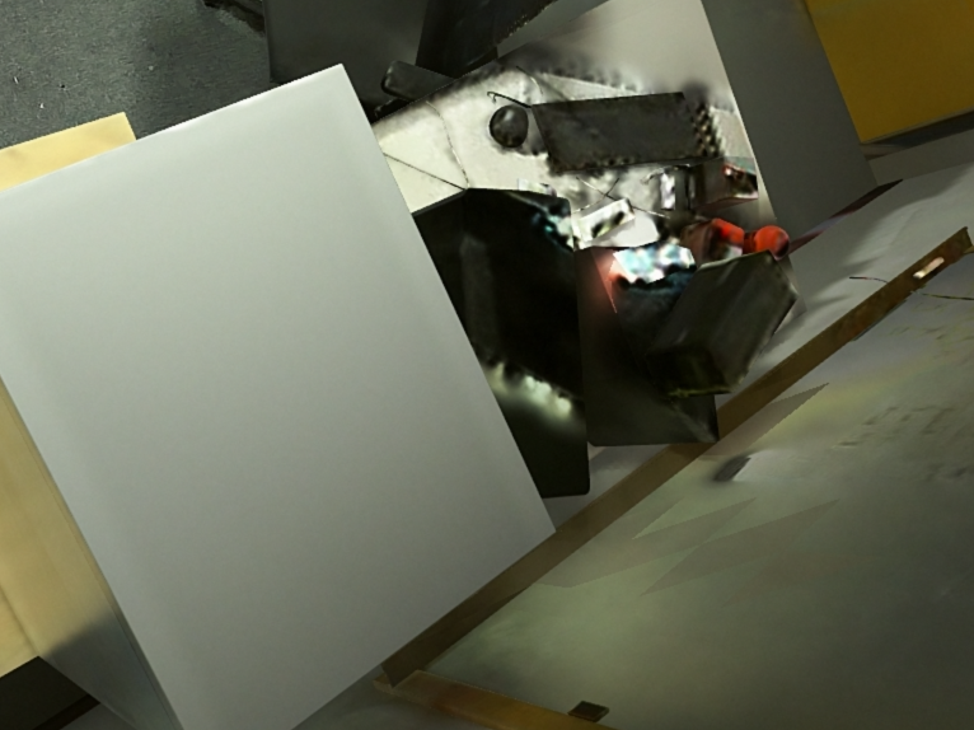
From end to end, how long is the black box? [feet] ~0.9 feet
How much distance separates the camera from the keyboard? [feet] ~7.4 feet
Tell me how wide the keyboard is. [feet] ~0.5 feet
What's the depth to the black box? [feet] ~5.4 feet
